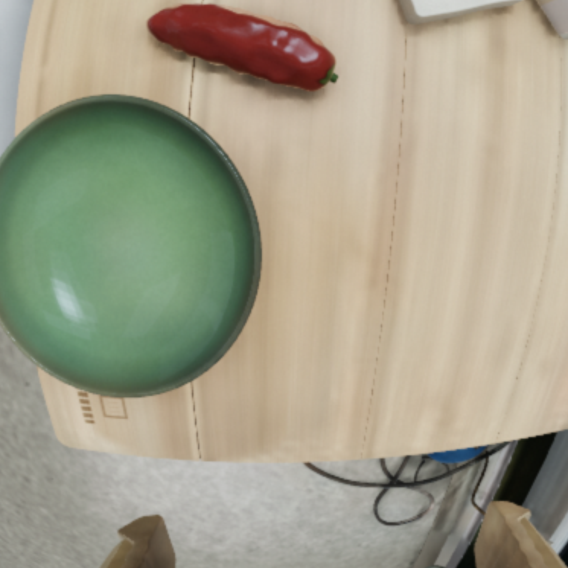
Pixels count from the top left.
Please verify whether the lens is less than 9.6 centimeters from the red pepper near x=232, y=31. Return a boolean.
False
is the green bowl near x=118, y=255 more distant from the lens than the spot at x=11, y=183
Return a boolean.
True
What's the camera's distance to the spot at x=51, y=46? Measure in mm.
223 millimeters
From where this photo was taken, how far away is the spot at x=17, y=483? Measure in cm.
88.5 centimeters
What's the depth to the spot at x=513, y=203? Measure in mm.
285 millimeters
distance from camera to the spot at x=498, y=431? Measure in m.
0.359 meters
